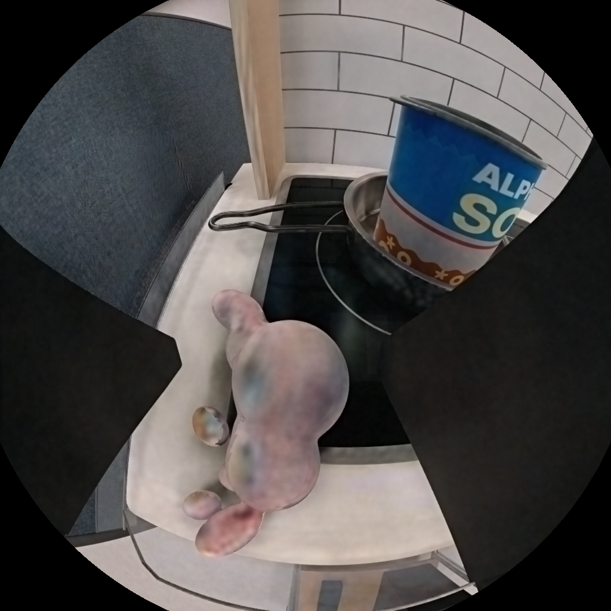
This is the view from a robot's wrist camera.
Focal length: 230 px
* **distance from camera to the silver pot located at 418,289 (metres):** 0.084
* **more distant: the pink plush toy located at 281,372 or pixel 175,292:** pixel 175,292
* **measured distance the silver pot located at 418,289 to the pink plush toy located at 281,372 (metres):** 0.062
